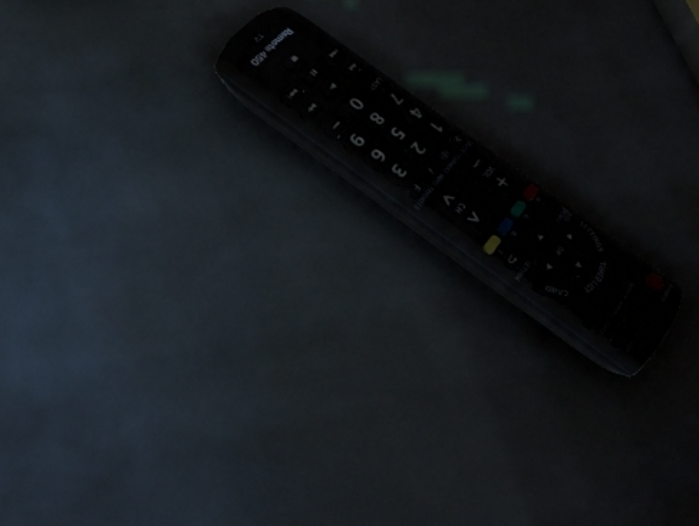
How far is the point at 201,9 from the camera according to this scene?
0.482m

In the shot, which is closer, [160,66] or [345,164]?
[345,164]

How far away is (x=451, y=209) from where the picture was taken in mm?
431

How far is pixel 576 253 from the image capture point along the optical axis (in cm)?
43.6

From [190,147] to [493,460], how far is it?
6.87 inches

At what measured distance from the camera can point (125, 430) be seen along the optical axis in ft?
1.265

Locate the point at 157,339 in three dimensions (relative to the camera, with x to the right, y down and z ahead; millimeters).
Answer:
(-71, 28, 404)

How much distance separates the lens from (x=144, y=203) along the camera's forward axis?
0.430 m

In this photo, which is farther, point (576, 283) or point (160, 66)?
point (160, 66)

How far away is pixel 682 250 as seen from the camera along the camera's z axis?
48.0 cm

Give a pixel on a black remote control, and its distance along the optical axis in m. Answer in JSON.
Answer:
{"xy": [458, 171], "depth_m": 0.442}

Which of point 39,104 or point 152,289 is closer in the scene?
point 152,289

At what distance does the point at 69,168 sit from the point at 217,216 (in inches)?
2.39

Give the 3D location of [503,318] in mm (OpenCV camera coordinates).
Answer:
(63, 22, 442)

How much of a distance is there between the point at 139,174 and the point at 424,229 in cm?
11.6

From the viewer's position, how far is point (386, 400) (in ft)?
1.357

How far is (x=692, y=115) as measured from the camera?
520mm

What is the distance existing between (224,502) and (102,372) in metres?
0.064
